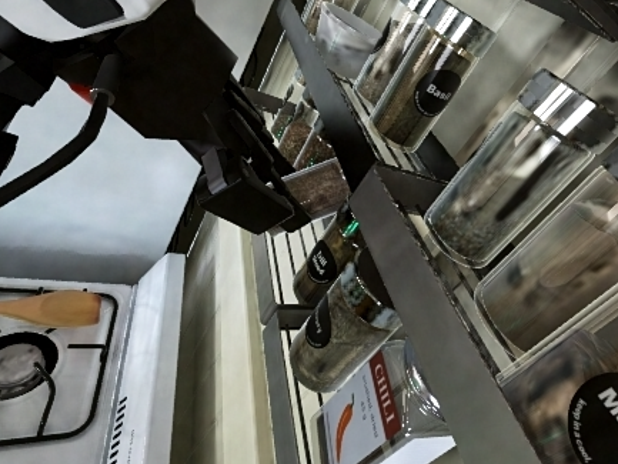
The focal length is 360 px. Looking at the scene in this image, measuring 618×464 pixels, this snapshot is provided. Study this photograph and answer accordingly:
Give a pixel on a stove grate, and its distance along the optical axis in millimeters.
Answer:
[104,351], 689 millimeters

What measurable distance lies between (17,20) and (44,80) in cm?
4.5

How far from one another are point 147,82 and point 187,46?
2.5 centimetres

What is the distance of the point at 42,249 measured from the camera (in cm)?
79.1

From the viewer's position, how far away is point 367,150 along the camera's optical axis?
181 millimetres

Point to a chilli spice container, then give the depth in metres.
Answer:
[381,414], 0.169 metres

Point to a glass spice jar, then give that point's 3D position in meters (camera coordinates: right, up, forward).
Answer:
(494, 203), at (0.083, 0.013, 0.147)

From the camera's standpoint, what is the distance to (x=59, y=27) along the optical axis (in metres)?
0.14

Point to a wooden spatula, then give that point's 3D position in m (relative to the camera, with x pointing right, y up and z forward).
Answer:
(69,307), at (-0.372, -0.110, 0.693)

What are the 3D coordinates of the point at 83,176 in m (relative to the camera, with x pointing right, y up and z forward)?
(-0.364, 0.104, 0.678)

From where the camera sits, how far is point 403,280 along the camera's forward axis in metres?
0.14

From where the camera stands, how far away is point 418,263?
136 mm

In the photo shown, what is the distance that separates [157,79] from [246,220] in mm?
86

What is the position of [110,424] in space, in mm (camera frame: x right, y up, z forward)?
(-271, -267, 636)

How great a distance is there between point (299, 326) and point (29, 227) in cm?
67.5

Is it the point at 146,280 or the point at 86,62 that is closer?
the point at 86,62

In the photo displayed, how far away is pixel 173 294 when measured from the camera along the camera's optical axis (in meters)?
0.69

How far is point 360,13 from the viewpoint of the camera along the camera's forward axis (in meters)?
0.37

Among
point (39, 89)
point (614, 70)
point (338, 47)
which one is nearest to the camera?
point (614, 70)

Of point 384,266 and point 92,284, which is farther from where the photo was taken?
point 92,284

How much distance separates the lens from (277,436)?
223mm
